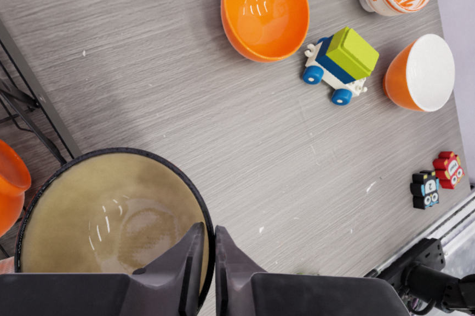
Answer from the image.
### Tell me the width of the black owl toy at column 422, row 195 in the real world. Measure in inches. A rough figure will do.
2 inches or so.

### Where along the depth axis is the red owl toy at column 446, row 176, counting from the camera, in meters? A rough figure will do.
About 0.45 meters from the camera.

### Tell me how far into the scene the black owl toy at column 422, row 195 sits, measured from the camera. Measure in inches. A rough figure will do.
17 inches, roughly.

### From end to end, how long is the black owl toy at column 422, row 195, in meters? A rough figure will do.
Approximately 0.08 meters.

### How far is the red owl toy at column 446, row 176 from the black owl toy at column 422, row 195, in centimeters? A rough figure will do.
roughly 8 centimeters

